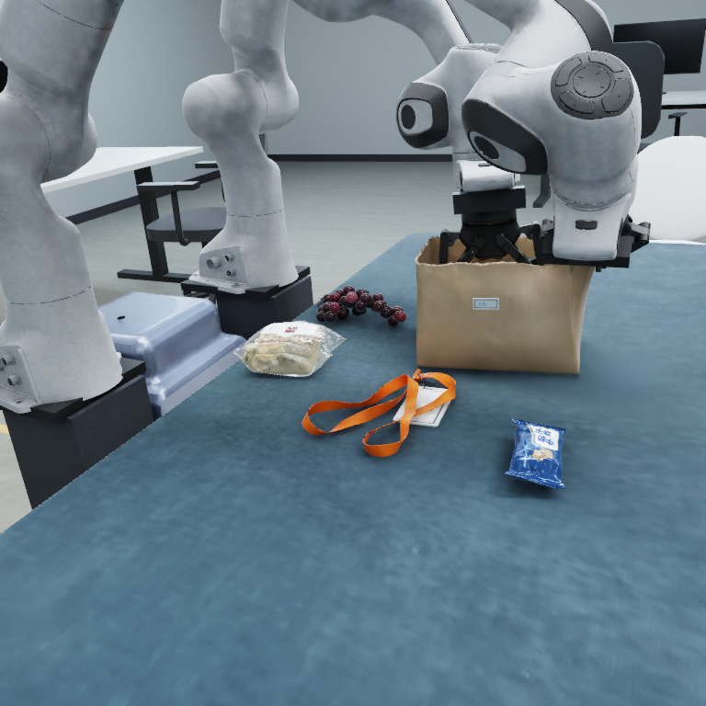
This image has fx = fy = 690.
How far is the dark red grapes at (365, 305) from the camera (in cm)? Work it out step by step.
Real span ~ 14.3 cm
Edge pixels: (320, 302), (402, 308)
Apparent span = sqrt((402 - 320)**2 + (308 - 302)**2) = 82 px
Distance = focal length * real span / apparent span = 690 * 14.3 / 82 = 120.3 cm
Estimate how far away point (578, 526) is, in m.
0.65
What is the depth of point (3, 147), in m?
0.78
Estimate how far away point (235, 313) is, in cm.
137.4
